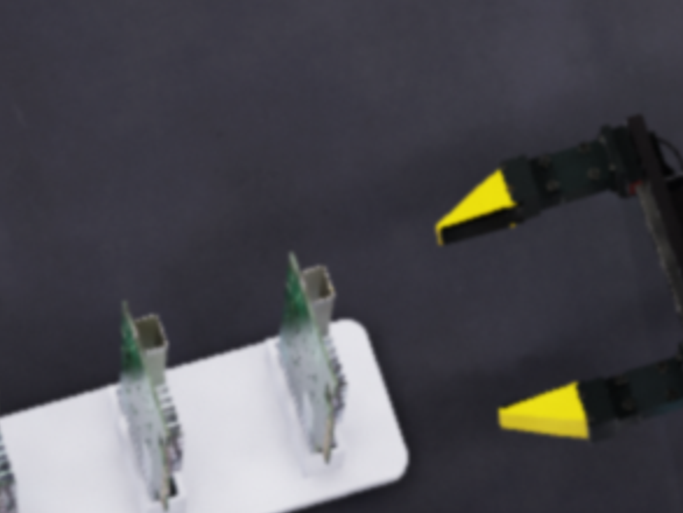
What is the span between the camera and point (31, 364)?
2.14 m

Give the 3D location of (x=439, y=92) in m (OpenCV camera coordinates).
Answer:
(0.046, -0.077, 2.195)

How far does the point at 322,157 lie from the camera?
7.152 ft

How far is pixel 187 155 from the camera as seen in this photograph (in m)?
2.18

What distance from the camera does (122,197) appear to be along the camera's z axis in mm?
2168

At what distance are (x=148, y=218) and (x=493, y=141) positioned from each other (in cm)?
16.7

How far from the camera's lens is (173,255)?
2.16 m

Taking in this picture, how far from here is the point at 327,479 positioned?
2.12 meters

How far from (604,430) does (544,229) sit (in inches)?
6.71

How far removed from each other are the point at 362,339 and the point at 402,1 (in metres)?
0.17

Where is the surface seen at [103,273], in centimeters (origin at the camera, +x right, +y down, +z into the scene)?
(-11.0, 0.8, 215.3)

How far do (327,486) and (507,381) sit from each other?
99mm

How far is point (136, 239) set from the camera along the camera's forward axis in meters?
2.16

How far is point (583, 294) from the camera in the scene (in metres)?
2.16
